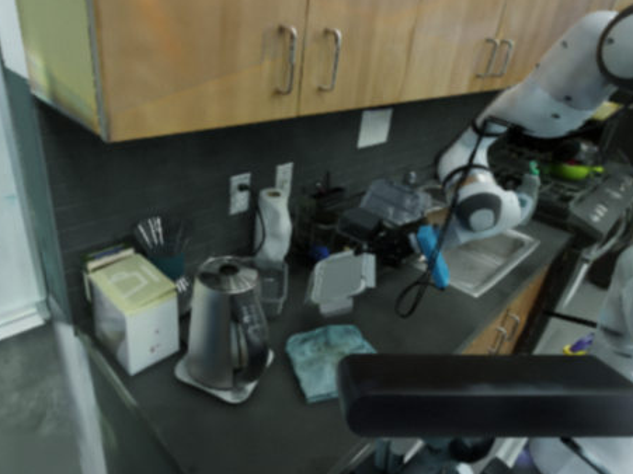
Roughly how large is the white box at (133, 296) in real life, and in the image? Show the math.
Real span: about 24.8 cm
Edge pixels: (127, 251), (144, 368)
Span in pixels = sqrt((144 - 127)^2 + (368 - 251)^2) = 118 px
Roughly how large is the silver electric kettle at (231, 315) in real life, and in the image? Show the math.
Real span: about 25.3 cm
Edge pixels: (225, 389), (237, 256)
Span in pixels = sqrt((237 - 225)^2 + (389 - 256)^2) = 134 px
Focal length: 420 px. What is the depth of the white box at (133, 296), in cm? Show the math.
Distance from the camera = focal length * real span / span in pixels = 420 * 24.8 / 118 = 88.3 cm
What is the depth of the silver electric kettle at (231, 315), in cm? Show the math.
Distance from the camera = focal length * real span / span in pixels = 420 * 25.3 / 134 = 79.3 cm
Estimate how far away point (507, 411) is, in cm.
23.1
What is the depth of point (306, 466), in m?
0.712
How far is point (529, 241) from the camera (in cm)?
154.9
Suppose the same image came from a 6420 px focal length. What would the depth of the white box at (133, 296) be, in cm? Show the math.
Distance from the camera = focal length * real span / span in pixels = 6420 * 24.8 / 118 = 1349.3 cm
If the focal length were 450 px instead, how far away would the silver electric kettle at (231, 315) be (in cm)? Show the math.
Distance from the camera = focal length * real span / span in pixels = 450 * 25.3 / 134 = 85.0 cm
